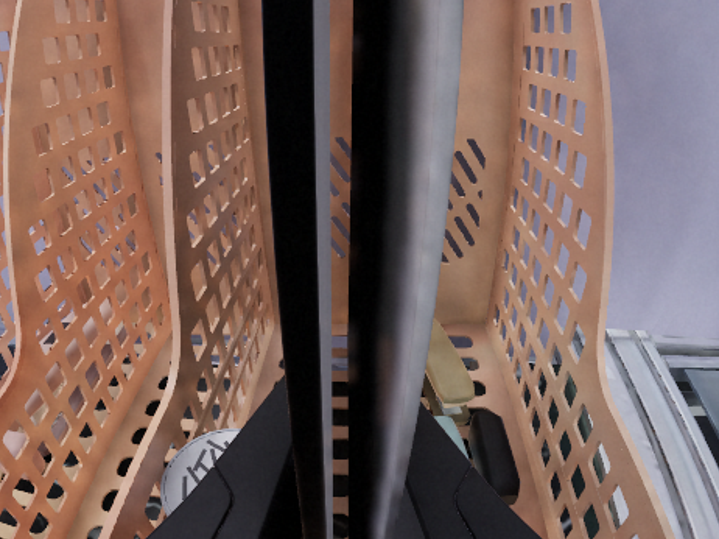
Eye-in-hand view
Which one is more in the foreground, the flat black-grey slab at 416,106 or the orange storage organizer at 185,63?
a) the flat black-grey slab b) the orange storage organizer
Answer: a
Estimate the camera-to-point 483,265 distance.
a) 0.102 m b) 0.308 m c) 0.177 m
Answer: b
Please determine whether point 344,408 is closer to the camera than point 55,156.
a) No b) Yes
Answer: a
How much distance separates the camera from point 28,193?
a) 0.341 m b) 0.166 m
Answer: b
